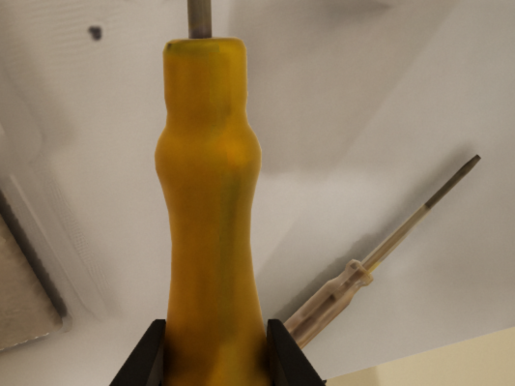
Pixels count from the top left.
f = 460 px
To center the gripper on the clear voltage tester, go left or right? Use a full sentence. Relative to the end effector, the clear voltage tester falls on the right.
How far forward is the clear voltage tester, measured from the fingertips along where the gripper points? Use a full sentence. Measured along the approach axis, the fingertips are short of the clear voltage tester by 0.040 meters.
